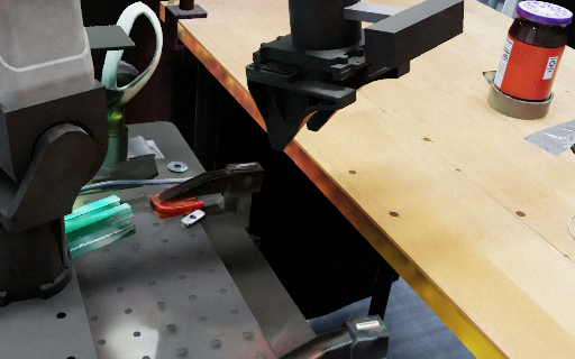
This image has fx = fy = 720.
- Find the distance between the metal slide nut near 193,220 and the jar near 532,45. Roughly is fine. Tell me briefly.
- About 48 centimeters apart.
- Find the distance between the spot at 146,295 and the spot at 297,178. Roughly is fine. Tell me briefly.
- About 100 centimeters apart.
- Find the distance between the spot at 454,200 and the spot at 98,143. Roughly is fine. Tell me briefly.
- About 40 centimeters apart.
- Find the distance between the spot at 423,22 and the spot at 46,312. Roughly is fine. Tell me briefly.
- About 32 centimeters apart.
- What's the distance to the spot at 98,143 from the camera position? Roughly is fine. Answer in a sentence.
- The depth is 44 centimeters.
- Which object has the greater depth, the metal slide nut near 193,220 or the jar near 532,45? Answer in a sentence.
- That would be the jar.
